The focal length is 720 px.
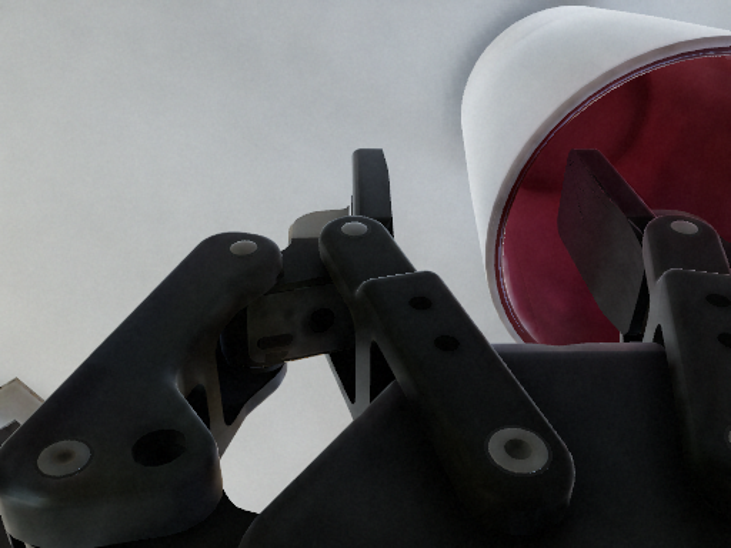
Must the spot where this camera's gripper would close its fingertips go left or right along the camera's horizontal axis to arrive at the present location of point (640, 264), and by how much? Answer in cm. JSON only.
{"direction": "right", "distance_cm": 2.3}

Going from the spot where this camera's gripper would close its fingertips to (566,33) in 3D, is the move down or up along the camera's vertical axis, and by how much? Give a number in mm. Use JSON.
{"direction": "up", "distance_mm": 40}

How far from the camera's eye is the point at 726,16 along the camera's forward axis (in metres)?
0.246

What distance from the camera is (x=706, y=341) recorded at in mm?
89

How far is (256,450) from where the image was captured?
0.325m

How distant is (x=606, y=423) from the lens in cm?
8.6

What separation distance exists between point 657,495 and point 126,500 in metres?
0.056

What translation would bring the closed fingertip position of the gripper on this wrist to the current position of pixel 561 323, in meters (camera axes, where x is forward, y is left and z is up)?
(0.026, -0.028, -0.034)

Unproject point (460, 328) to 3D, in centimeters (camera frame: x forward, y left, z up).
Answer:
(9.1, -1.2, -0.7)

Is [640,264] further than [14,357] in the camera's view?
No

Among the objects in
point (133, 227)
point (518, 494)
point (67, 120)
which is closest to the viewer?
point (518, 494)

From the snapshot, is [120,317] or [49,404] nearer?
[49,404]

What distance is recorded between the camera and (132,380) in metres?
0.088

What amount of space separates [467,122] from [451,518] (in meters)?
0.164

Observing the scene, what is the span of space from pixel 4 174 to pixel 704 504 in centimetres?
24.3

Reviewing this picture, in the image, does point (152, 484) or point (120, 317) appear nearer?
point (152, 484)

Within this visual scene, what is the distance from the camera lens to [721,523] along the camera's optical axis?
0.074m

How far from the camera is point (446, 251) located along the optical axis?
283 millimetres

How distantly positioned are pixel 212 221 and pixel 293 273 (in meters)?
0.155

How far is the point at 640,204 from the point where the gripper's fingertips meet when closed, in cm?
4.3

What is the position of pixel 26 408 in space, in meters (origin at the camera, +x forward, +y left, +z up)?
(0.299, 0.140, -0.056)

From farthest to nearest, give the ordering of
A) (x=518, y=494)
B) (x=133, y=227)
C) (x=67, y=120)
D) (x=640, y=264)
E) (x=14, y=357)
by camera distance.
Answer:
(x=14, y=357)
(x=133, y=227)
(x=67, y=120)
(x=640, y=264)
(x=518, y=494)

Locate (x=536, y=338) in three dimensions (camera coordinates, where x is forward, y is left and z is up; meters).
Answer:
(0.175, -0.041, -0.016)

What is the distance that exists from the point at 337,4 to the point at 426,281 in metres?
0.159

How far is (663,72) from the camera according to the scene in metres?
0.232

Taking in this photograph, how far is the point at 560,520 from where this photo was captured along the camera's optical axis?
0.239 ft

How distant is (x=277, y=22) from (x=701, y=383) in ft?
0.620
